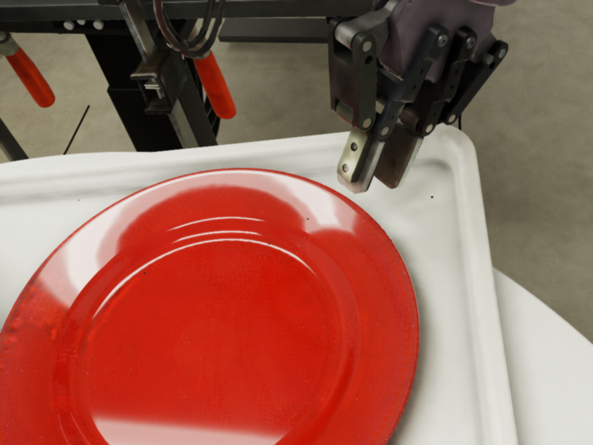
Depth reading at the spot at (40, 437)? Answer: Somewhere near 16.3in.
Along the viewing direction, how far away is the spot at (296, 72)? Answer: It's roughly 66.9in from the lens.
I need to know which of the spot at (261, 159) and the spot at (175, 60) is farther from the camera. Answer: The spot at (175, 60) lies farther out.
how far away is the spot at (117, 86) from the camera in this shot Answer: About 29.7in from the camera.
If I'm looking through this camera, how far away is the spot at (59, 38)? Answer: I'd say 77.1in.
Work out how far the spot at (423, 179) is from the spot at (59, 38). Answer: Just about 66.7in.
Determine the distance from the spot at (296, 72) to the spot at (40, 437). Answer: About 54.3in apart.
